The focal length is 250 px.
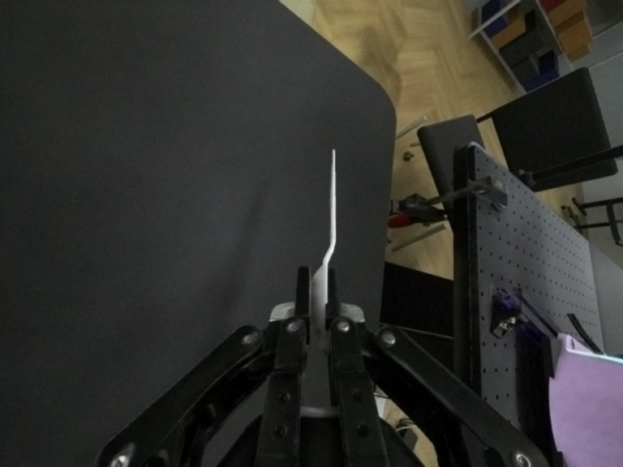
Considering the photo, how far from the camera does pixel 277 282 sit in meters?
0.263

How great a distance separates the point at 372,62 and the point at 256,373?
2013 mm

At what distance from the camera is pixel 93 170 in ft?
0.638

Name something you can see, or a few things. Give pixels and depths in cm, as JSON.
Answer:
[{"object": "white utensil", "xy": [321, 298], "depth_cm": 12.4}]

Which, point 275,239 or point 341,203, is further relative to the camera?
point 341,203

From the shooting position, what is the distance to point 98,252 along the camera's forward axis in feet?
0.619

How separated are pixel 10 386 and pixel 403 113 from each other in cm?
205.3

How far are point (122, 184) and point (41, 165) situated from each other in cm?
4.8

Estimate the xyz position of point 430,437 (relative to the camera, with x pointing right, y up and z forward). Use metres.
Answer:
(0.045, -0.077, 0.093)

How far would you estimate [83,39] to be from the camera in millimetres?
203

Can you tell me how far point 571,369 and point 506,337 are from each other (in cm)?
7.2

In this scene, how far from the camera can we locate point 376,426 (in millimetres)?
73

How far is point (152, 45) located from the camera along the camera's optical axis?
0.757 feet

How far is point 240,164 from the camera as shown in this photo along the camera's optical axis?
0.260 m

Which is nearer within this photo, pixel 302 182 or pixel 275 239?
pixel 275 239

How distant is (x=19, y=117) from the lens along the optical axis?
0.176 metres

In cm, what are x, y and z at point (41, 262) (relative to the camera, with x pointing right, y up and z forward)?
(-18.7, -2.0, 17.2)

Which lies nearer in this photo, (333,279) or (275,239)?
(333,279)
